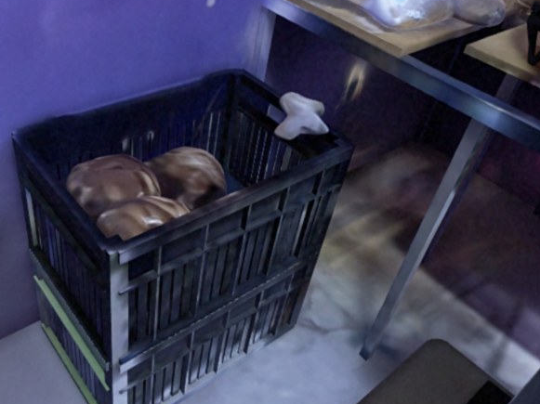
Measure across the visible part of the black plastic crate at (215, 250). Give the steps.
True span ≈ 46.3 cm
Edge pixels: (133, 94), (247, 292)
Span in the image = √((247 - 133)² + (292 - 94)²) = 228 px
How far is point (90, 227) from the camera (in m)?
0.81
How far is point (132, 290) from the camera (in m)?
0.87
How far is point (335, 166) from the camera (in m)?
1.06
